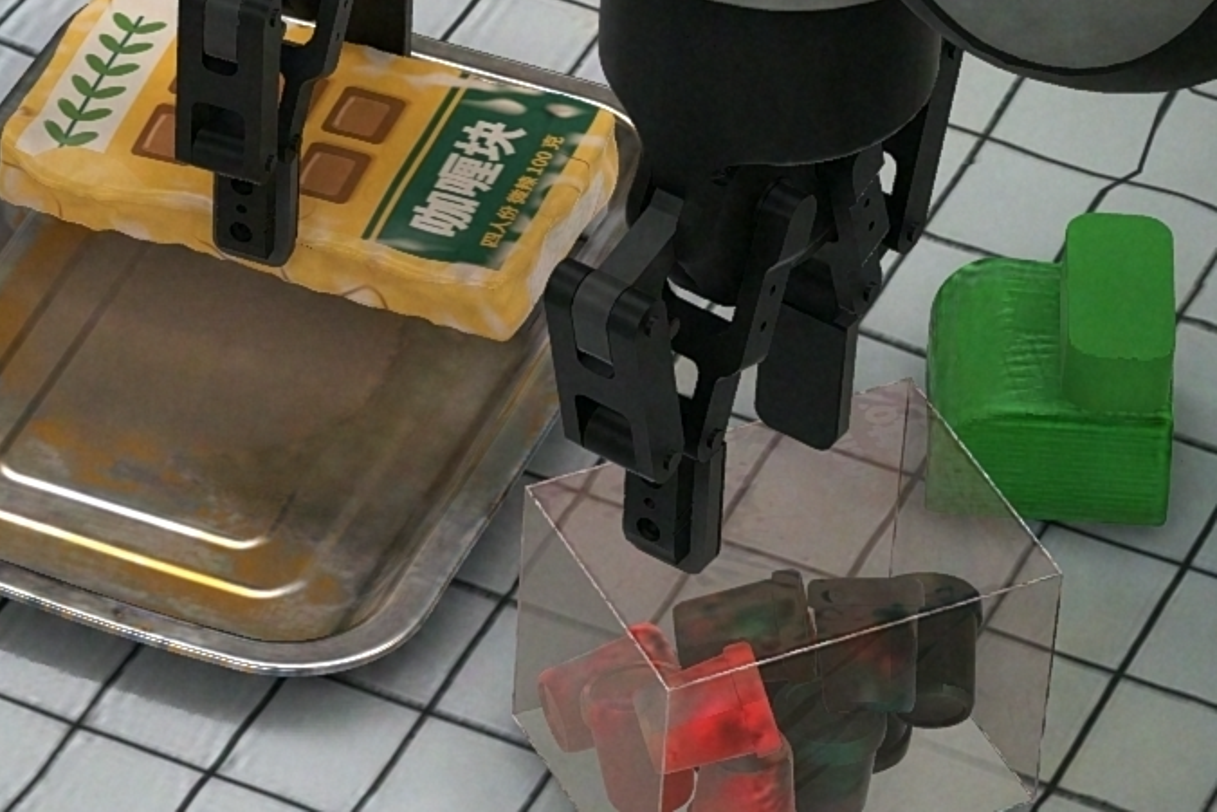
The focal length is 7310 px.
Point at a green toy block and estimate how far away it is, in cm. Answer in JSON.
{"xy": [1088, 417], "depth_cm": 190.1}
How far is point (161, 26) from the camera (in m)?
2.011
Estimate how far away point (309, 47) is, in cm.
191.3
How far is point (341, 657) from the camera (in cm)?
185.3
